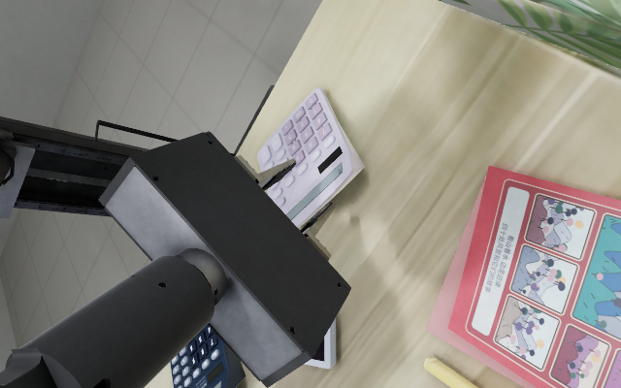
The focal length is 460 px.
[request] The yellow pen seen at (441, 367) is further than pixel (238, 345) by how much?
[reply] I'd say 9.7 centimeters.
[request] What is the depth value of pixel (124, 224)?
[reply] That's 28.1 centimeters.
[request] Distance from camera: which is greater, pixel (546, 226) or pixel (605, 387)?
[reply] That would be pixel (546, 226).
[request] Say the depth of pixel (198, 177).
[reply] Close to 29.3 centimeters.
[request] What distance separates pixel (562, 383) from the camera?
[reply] It's roughly 30.7 centimeters from the lens.
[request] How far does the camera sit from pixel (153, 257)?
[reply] Roughly 28.1 centimeters from the viewpoint.
